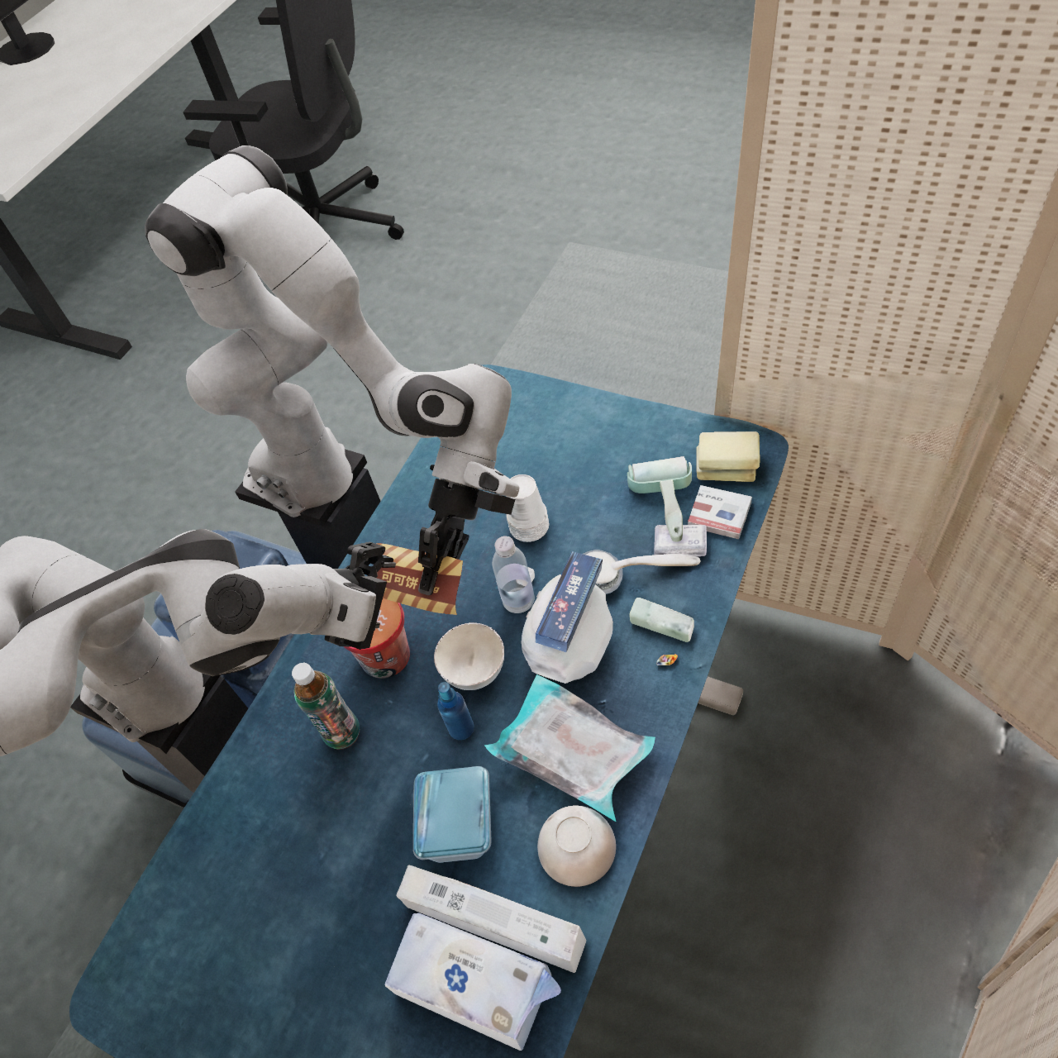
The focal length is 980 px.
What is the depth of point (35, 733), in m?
1.094
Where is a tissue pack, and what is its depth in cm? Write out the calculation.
Location: (451, 973)
Endpoints: (399, 947), (538, 1009)
Size in pixels = √((538 − 399)² + (1009 − 947)²) = 152 px
True size ≈ 20.0 cm
Distance = focal length × true size ÷ size in pixels = 980 × 20.0 ÷ 152 = 128.9 cm
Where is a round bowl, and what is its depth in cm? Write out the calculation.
Location: (457, 652)
Endpoints: (434, 656), (503, 656)
Size in pixels = 503 − 434 = 69 px
True size ≈ 11.5 cm
Distance = focal length × true size ÷ size in pixels = 980 × 11.5 ÷ 69 = 163.3 cm
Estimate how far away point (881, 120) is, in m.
1.351
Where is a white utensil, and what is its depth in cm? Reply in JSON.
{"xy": [609, 572], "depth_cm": 169.5}
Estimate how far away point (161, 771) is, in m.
2.024
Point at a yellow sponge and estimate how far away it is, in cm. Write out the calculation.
Location: (712, 455)
Endpoints: (698, 451), (759, 450)
Size in pixels = √((759 − 698)² + (451 − 450)²) = 61 px
True size ≈ 10.9 cm
Distance = focal length × true size ÷ size in pixels = 980 × 10.9 ÷ 61 = 175.1 cm
